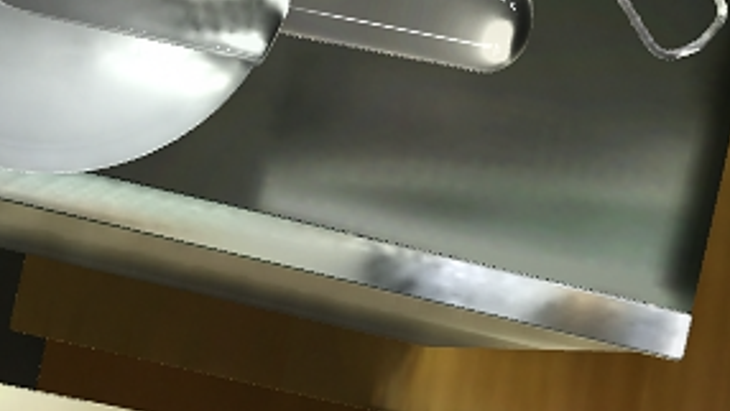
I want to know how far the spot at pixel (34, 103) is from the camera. 75.3 cm
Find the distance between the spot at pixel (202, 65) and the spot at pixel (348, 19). 4.1 cm
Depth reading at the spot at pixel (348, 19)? 75.5 cm
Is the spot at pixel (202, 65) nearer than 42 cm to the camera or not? Nope
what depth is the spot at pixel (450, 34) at 75.5 cm
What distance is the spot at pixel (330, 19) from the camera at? 75.5 cm
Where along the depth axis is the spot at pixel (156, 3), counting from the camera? 74.1 cm
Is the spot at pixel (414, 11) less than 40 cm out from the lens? Nope
